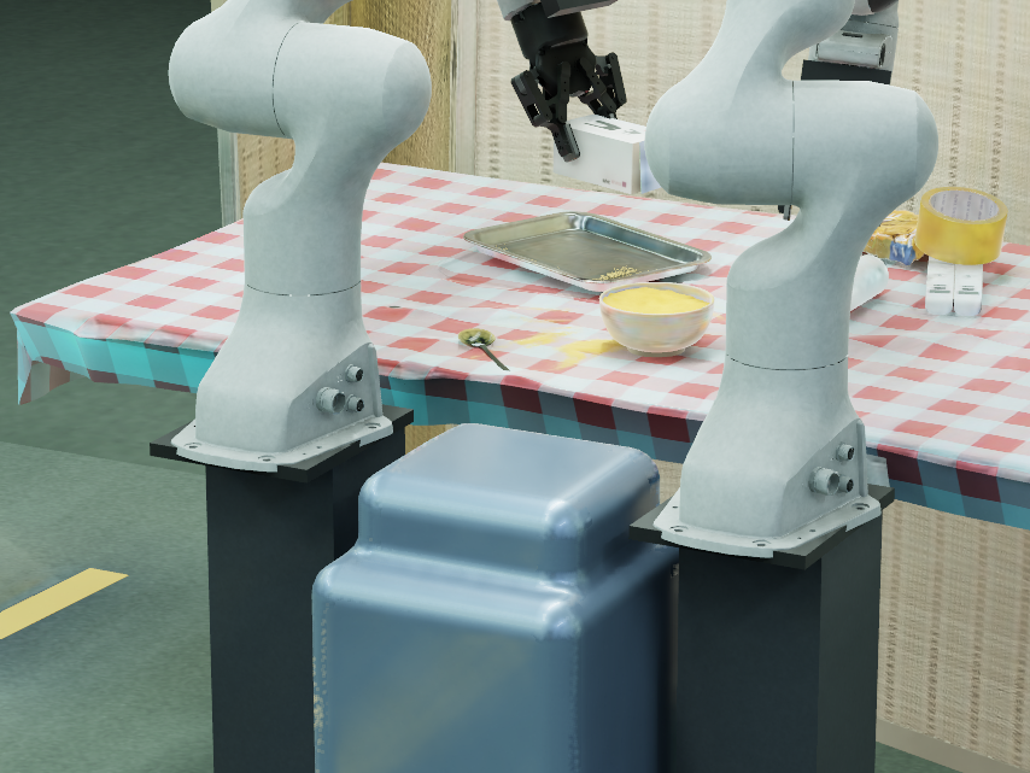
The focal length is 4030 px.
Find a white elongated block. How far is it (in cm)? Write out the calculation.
Pixel: (949, 280)
Edges: (926, 284), (981, 287)
Size in pixels = √((981 - 926)² + (287 - 284)²) = 55 px
Actual size ≈ 5.8 cm
Distance = focal length · actual size / size in pixels = 4030 · 5.8 / 55 = 425.0 cm
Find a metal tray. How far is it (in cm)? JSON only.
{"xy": [614, 261], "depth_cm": 440.5}
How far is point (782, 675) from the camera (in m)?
3.63
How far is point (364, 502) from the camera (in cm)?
363.9
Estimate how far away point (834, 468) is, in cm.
358.6
